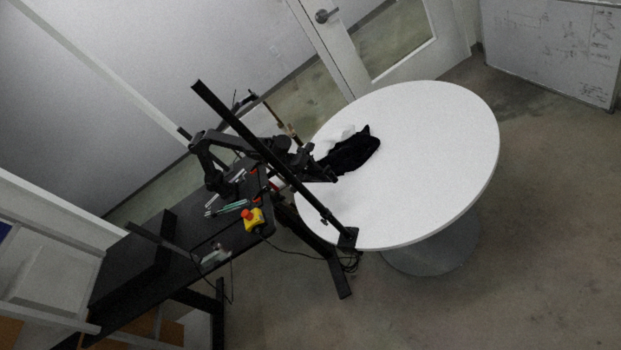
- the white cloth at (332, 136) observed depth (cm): 132
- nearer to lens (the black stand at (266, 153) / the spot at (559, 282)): black stand at (266, 153)
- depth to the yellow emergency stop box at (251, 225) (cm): 117
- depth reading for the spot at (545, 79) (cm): 184
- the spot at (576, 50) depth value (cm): 155
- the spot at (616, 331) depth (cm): 113
